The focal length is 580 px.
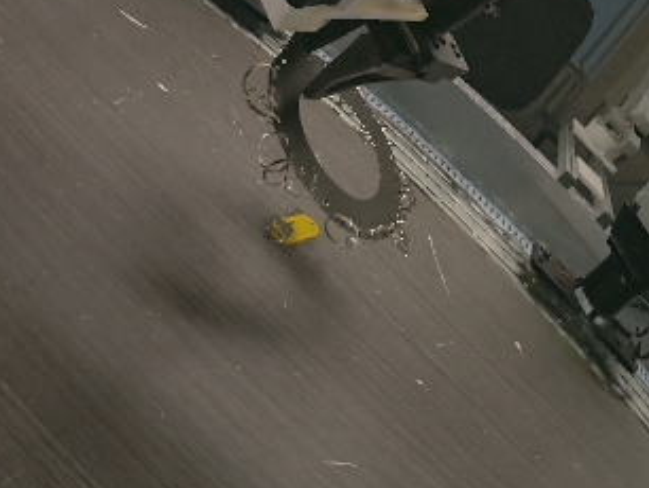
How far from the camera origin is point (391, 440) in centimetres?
37.0

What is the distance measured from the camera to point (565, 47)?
197.4 centimetres

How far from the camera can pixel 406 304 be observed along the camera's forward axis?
0.484 m

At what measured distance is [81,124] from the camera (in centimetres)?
38.4

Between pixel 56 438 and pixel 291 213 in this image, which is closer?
pixel 56 438

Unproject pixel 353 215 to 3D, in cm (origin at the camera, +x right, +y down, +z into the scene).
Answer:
(1.8, -1.7, 36.1)

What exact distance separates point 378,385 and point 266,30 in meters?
0.479

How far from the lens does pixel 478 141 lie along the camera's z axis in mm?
910

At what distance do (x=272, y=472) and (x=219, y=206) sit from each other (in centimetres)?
19.8

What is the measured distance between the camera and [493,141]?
967 millimetres

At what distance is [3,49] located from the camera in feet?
1.255

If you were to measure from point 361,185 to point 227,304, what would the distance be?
0.826 feet

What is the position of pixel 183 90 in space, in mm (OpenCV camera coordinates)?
(-123, -137, 495)

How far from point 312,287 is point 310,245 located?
4.5 centimetres

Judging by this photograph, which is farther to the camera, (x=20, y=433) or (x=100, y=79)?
(x=100, y=79)

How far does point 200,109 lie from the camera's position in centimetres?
49.0

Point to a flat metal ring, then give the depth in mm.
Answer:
(289, 128), 339 mm
